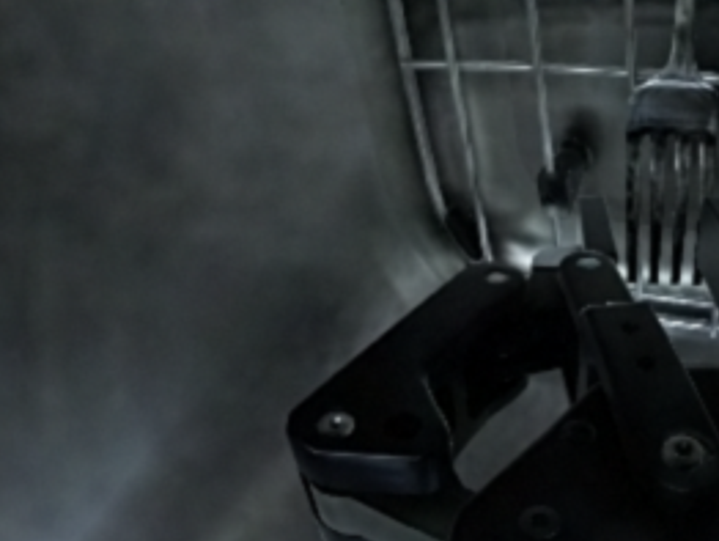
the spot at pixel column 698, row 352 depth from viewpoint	19.5 cm
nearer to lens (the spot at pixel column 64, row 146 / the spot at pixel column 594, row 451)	the spot at pixel column 594, row 451
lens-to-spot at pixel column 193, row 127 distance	15.2 cm
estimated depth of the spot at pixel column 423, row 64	18.7 cm
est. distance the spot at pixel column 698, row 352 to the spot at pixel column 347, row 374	15.4 cm
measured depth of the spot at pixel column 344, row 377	9.7 cm
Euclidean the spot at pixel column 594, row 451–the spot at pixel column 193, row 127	11.9 cm
